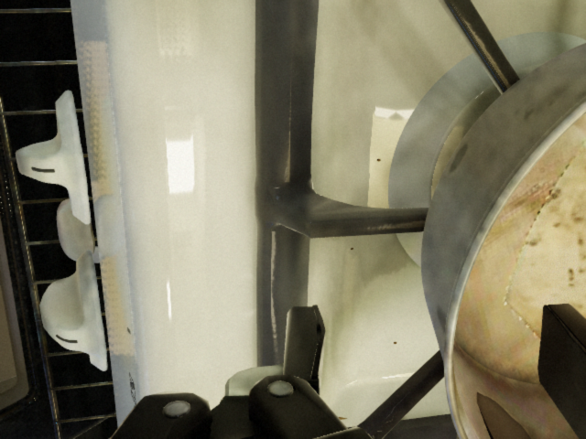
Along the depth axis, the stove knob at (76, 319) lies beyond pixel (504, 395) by 54 millimeters.
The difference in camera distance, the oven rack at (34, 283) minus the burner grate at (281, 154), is 357 millimeters.
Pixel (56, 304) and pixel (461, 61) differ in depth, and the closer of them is pixel (461, 61).
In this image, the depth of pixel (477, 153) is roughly 193 millimeters.
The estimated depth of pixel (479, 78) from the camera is 252 millimeters.
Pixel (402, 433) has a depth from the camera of 296 millimeters.
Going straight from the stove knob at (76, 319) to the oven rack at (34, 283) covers 315 millimeters.
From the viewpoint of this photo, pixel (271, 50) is 215 millimeters away.
